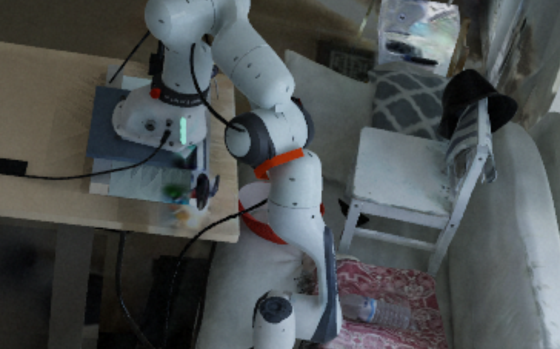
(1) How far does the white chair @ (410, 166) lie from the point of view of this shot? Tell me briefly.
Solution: Maybe 262cm.
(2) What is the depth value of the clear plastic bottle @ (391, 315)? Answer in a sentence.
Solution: It's 240cm away.
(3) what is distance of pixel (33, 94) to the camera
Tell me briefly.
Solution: Maybe 241cm.
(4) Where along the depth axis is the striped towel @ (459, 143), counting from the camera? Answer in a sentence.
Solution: The striped towel @ (459, 143) sits about 243cm away.
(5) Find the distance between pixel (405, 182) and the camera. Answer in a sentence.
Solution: Its depth is about 258cm.
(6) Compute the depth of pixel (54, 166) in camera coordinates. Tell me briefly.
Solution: Depth: 223cm.
